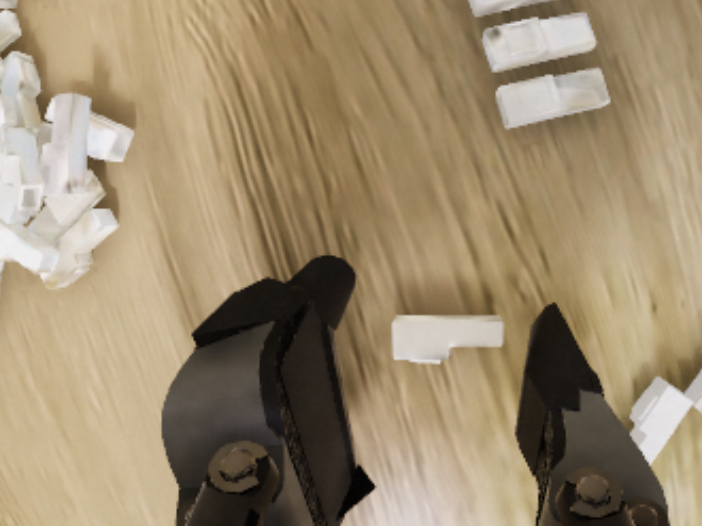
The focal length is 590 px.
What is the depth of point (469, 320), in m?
0.135
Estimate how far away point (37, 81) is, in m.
0.133
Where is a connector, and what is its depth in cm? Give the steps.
Location: (447, 333)
Endpoints: (391, 339), (501, 339)
Span in pixels = 501 − 391 = 110 px
Actual span ≈ 2.6 cm
Depth = focal length × actual span / span in pixels = 590 × 2.6 / 110 = 13.9 cm
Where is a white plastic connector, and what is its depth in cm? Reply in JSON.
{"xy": [586, 96], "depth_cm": 12.5}
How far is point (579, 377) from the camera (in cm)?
10.7
